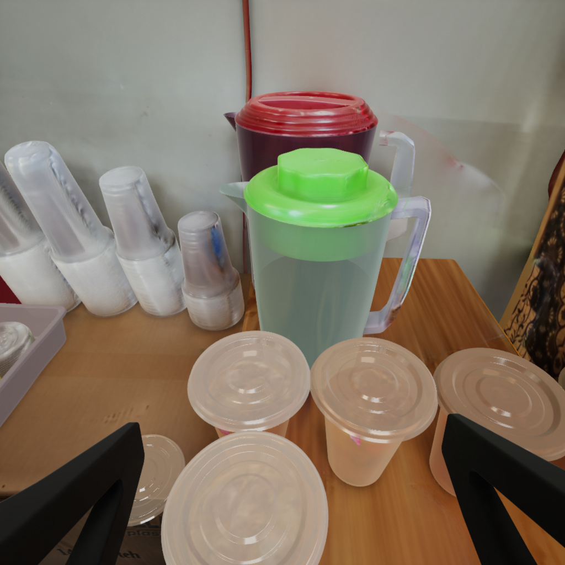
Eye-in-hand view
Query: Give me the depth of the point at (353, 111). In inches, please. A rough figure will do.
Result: 15 inches
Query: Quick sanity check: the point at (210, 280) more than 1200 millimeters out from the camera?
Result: no
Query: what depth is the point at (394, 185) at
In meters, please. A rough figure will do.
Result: 0.44 meters
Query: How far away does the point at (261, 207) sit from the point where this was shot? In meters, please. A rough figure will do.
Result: 0.29 meters
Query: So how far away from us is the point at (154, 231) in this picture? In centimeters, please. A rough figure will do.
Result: 51 centimeters
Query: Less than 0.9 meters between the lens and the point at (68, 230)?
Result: yes
